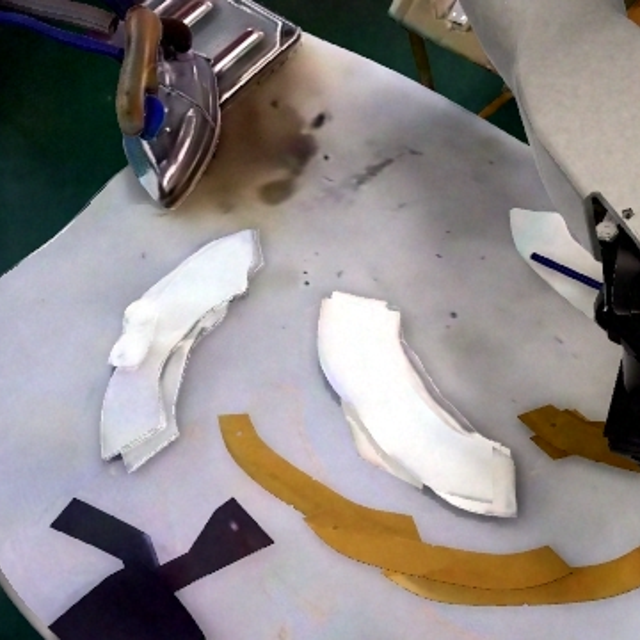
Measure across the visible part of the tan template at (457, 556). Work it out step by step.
Physical size ≈ 20.6 cm
Opposite edges: (311, 529), (563, 577)
Apparent size = √((563 - 311)² + (577 - 529)²) = 257 px
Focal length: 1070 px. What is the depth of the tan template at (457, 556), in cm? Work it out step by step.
Depth = focal length · physical size / apparent size = 1070 · 20.6 / 257 = 85.8 cm
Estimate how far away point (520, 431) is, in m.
0.896
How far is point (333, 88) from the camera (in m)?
1.184
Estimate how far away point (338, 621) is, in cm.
82.5
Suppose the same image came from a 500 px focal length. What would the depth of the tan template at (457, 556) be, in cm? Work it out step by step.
Depth = focal length · physical size / apparent size = 500 · 20.6 / 257 = 40.1 cm
